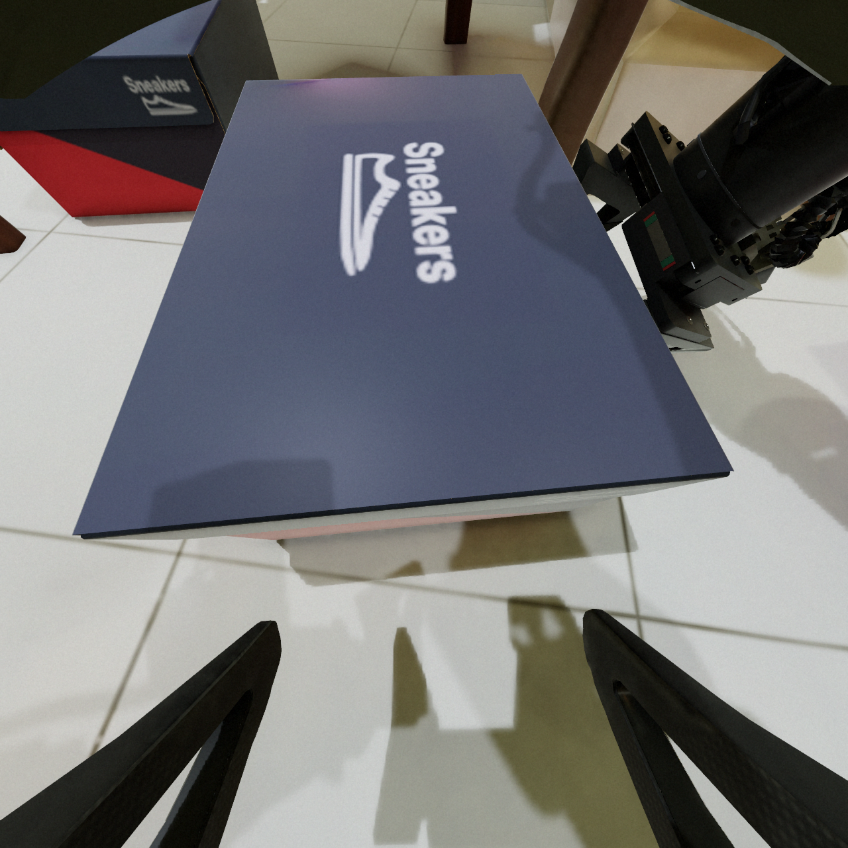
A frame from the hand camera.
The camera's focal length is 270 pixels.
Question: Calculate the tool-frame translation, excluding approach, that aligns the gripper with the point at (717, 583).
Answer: Shift 19.3 centimeters right and 6.8 centimeters down.

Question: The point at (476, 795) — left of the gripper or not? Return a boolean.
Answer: false

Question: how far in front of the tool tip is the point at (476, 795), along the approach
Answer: Looks like 2.0 centimeters.

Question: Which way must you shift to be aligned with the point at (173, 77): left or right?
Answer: Left, that's it.

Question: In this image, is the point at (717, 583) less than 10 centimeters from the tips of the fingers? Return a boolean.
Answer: false

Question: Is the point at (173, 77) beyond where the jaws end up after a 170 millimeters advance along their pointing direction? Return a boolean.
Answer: true

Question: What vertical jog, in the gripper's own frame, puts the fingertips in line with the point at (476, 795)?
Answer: The gripper should go 14.1 centimeters down.

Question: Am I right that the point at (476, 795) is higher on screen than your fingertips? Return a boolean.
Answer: False.

